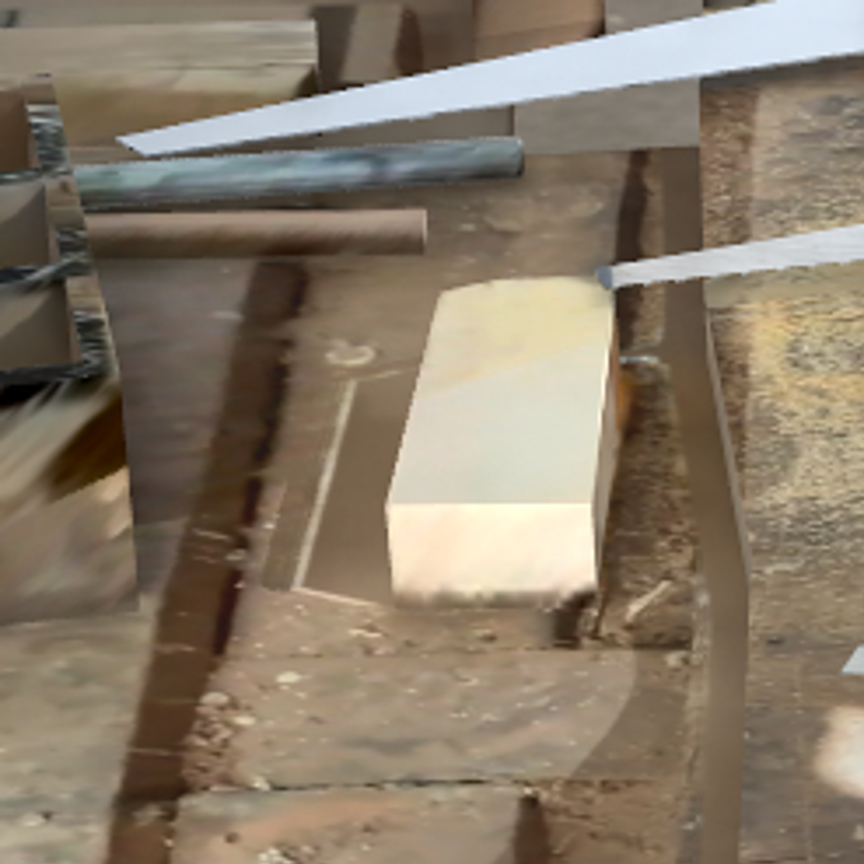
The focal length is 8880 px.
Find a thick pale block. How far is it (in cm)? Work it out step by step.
Location: (477, 533)
Opposite edges: (406, 433), (611, 454)
Apparent size = sqrt((611 - 406)^2 + (454 - 433)^2) = 206 px
Real size ≈ 9.9 cm
Distance = focal length * real size / apparent size = 8880 * 9.9 / 206 = 426.8 cm
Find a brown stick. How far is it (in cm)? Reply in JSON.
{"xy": [383, 232], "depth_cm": 450.4}
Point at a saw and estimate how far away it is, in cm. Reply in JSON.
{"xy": [718, 43], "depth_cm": 465.2}
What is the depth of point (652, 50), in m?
4.652
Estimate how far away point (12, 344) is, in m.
4.184
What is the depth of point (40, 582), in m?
4.099
